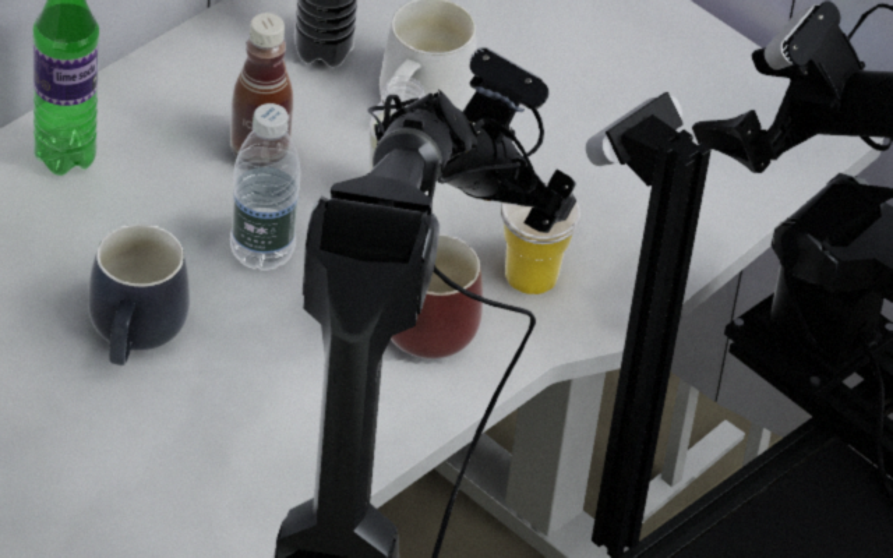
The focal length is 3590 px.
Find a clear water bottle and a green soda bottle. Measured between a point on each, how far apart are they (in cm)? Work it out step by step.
Clear water bottle: pixel (254, 214), depth ≈ 327.6 cm
Green soda bottle: pixel (66, 138), depth ≈ 335.8 cm
Gap in the image plane ≈ 19.4 cm
Depth gap = 335.8 − 327.6 = 8.2 cm
Distance = √(gap in the image plane² + depth gap²) = √(19.4² + 8.2²) = 21.1 cm
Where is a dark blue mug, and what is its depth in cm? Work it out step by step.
Location: (148, 258)
Edge pixels: (138, 224), (138, 350)
Size in the image = 350 − 224 = 126 px
Real size ≈ 11.3 cm
Distance = focal length × real size ÷ size in the image = 3590 × 11.3 ÷ 126 = 322.0 cm
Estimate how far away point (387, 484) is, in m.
3.163
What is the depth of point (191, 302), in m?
3.298
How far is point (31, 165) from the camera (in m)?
3.406
